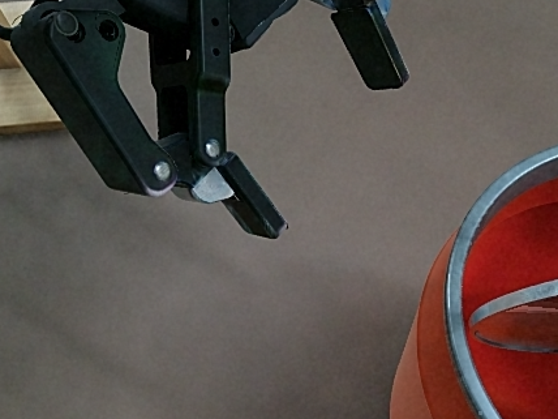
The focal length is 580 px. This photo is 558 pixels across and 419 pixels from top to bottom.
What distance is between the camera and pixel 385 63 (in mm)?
254

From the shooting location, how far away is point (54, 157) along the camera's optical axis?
539mm

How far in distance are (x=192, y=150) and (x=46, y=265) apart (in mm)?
329

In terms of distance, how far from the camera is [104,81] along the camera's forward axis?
17.3 centimetres

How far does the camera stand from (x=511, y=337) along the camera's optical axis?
0.235 metres

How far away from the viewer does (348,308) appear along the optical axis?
1.424 feet

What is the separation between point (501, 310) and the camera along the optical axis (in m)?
0.182

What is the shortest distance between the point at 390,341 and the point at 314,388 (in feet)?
0.213

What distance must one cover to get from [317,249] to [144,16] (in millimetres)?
301

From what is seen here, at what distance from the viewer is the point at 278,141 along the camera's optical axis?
527 mm

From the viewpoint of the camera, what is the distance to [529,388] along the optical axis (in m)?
0.363

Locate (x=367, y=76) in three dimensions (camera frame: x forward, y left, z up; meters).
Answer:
(0.268, -0.041, 0.060)

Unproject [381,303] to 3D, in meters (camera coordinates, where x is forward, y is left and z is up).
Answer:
(0.434, -0.079, -0.072)

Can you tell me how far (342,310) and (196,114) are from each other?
0.274m

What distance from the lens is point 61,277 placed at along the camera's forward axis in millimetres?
473

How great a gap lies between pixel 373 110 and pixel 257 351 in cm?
24.7

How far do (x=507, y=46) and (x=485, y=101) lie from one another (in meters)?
0.078

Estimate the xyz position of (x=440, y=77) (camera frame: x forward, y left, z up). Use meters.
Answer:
(0.551, -0.156, 0.124)
